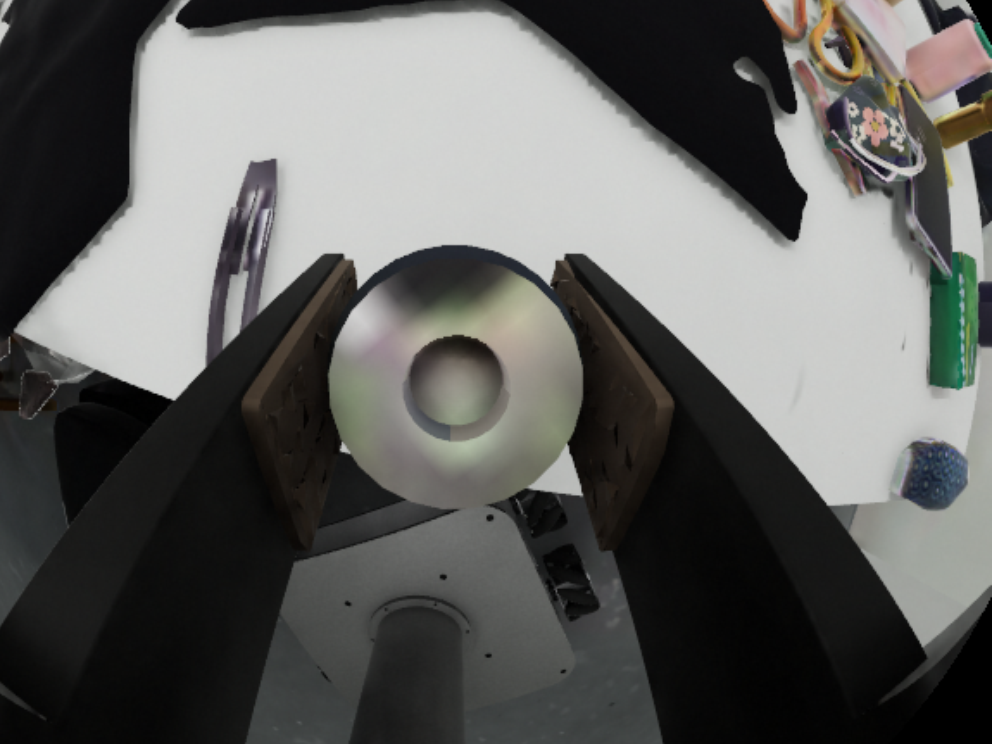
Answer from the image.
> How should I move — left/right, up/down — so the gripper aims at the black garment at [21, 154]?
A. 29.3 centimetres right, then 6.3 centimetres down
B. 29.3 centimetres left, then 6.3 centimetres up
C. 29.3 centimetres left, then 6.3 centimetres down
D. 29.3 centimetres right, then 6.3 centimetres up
B
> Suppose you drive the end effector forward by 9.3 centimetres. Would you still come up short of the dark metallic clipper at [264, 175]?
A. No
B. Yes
B
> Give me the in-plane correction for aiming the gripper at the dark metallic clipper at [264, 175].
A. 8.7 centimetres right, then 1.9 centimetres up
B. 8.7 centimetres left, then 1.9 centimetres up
B
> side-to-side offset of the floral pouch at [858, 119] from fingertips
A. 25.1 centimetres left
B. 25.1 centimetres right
B
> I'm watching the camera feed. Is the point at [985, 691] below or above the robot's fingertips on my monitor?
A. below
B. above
A
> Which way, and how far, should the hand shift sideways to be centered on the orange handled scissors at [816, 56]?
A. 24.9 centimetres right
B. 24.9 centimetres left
A
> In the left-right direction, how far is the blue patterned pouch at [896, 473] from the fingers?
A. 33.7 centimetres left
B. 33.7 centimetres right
B
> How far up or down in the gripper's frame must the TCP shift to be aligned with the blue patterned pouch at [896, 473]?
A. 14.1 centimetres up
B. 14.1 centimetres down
B
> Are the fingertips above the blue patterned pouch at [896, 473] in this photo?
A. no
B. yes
B
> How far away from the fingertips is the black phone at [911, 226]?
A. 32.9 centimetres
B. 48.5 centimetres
A
